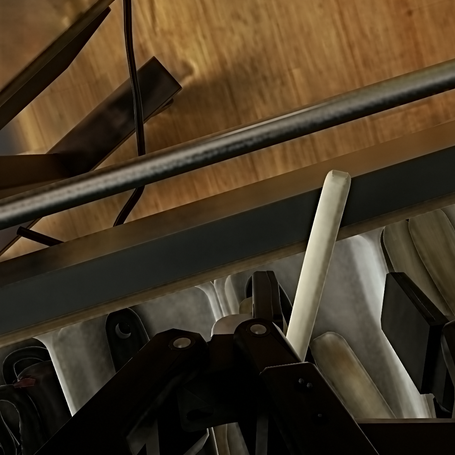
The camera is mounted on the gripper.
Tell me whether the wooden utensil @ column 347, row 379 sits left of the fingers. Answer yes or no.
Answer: No.
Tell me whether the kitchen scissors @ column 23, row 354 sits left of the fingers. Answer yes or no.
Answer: Yes.
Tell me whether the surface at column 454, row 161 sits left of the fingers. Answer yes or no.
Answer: No.
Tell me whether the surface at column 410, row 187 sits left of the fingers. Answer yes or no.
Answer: No.
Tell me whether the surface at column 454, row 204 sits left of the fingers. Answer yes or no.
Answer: No.
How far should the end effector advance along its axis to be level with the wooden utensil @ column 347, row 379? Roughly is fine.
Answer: 4 inches.
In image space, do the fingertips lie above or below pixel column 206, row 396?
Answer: Above.
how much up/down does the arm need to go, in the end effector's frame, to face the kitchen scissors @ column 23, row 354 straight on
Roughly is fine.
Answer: Down by 4 inches.
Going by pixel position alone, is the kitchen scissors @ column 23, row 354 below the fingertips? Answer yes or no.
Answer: Yes.
